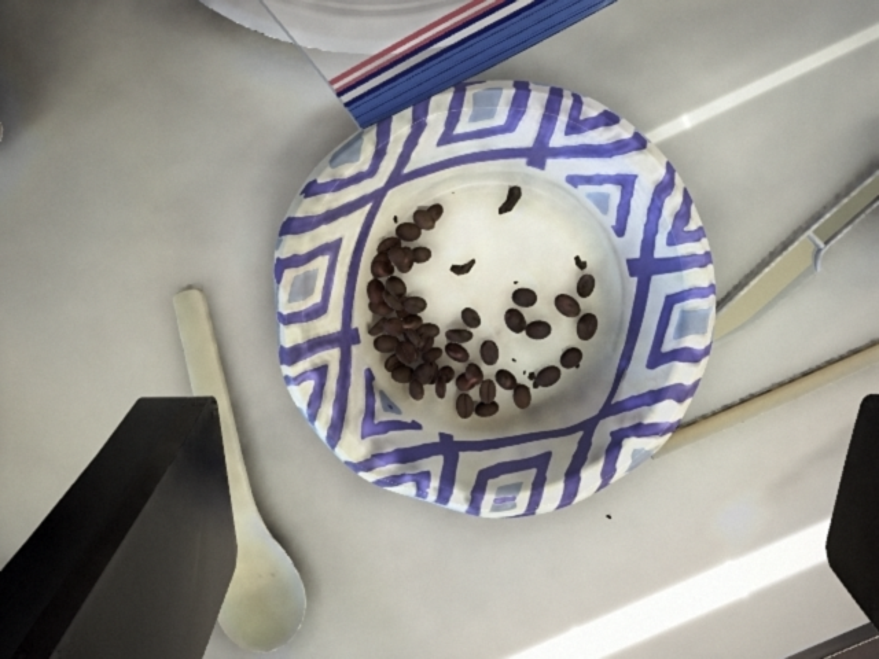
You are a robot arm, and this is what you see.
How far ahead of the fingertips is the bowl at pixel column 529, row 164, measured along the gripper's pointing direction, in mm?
Looks like 203 millimetres.
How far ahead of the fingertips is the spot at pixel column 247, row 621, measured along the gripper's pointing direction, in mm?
Looks like 154 millimetres.
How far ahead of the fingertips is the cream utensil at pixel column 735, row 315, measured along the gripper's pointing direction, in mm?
Looks like 191 millimetres.
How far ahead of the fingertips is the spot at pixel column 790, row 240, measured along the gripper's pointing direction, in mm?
Looks like 200 millimetres.
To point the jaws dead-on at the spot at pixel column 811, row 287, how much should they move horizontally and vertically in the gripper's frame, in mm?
You'd move 133 millimetres right and 52 millimetres down.
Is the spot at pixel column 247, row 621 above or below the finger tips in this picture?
The spot at pixel column 247, row 621 appears below the finger tips in the picture.
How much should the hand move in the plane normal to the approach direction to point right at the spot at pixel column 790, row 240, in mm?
You'd move 124 millimetres right and 34 millimetres down.
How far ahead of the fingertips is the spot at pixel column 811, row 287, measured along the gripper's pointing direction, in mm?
Looks like 196 millimetres.
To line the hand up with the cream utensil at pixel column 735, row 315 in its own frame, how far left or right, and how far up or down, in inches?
Move 4.1 inches right and 2.4 inches down.
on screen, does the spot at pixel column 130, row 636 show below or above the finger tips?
In the 2D image, the spot at pixel column 130, row 636 is below the finger tips.
